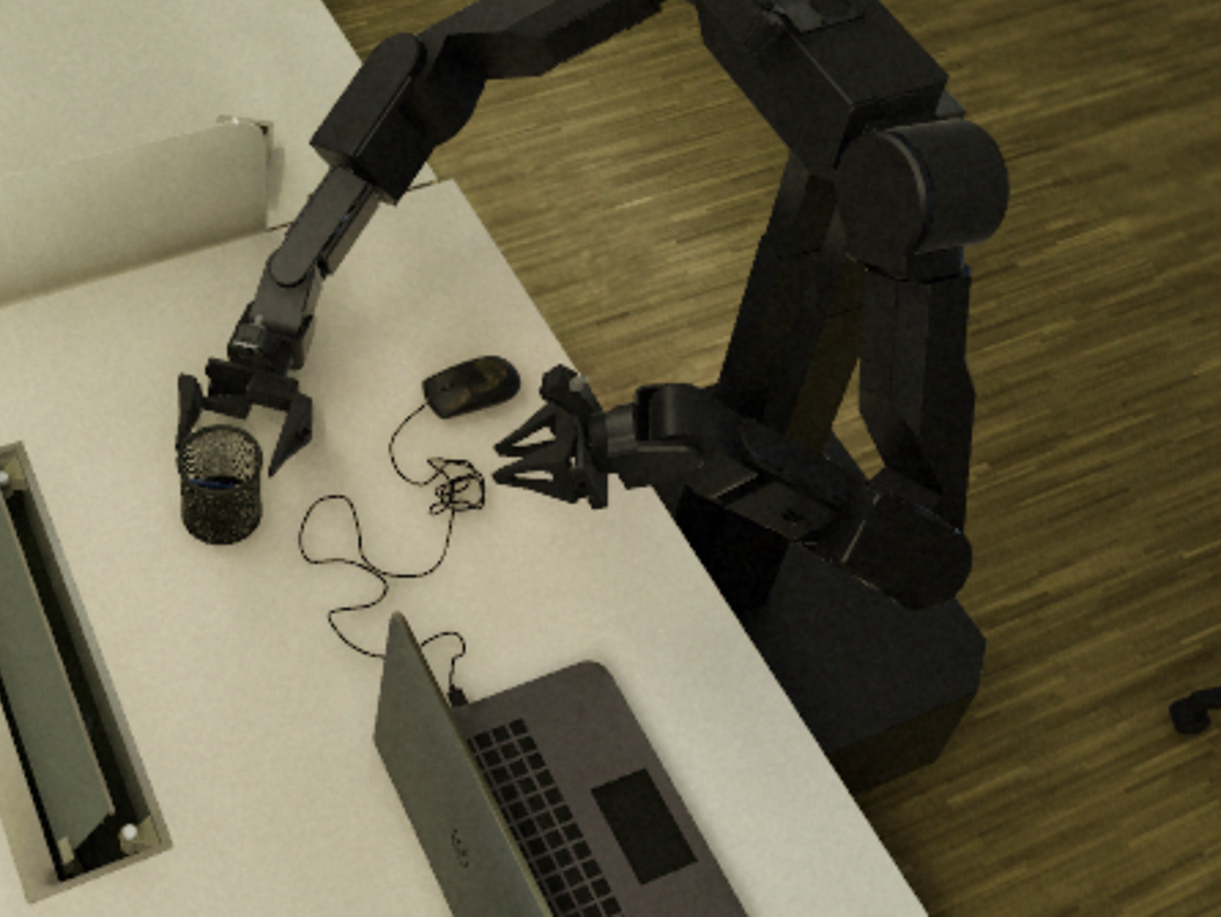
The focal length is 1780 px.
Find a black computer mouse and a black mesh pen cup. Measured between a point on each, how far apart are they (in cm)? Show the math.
Black computer mouse: at (483, 384), depth: about 198.0 cm
Black mesh pen cup: at (236, 510), depth: about 181.9 cm
Offset in the image plane: about 28.4 cm
Depth offset = 198.0 - 181.9 = 16.1 cm
Straight-line distance = sqrt(offset in the image plane^2 + depth offset^2) = sqrt(28.4^2 + 16.1^2) = 32.6 cm
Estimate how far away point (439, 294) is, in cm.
210.9
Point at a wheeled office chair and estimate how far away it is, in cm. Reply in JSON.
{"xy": [1192, 718], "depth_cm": 266.1}
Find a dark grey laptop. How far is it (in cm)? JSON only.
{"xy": [557, 817], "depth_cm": 165.8}
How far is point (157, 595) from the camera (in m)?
1.813
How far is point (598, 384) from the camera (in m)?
3.096
